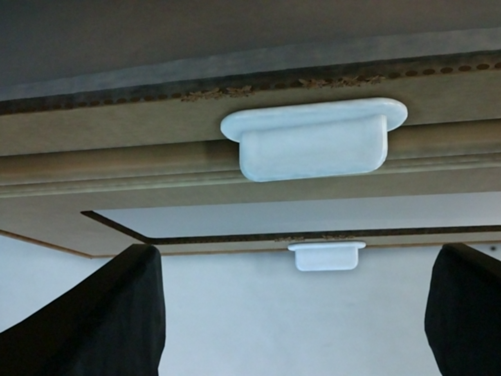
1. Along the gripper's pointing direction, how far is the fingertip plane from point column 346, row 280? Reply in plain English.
Point column 346, row 280 is 12.7 cm ahead.
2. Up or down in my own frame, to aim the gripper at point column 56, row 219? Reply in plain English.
For pointing at point column 56, row 219, the required vertical shift in the gripper frame is down.
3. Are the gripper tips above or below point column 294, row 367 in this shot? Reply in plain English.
In the shot, the gripper tips are above point column 294, row 367.
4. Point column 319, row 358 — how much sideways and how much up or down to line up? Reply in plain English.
2.7 cm to the right and 11.2 cm down to line up with point column 319, row 358.
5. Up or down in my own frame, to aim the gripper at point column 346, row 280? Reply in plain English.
In the gripper's own frame, pointing straight at point column 346, row 280 requires the gripper to move down.
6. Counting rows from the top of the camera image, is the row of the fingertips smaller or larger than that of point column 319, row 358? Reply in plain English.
The row number is smaller for the fingertips.
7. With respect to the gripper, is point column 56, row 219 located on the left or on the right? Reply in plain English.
Left, that's it.
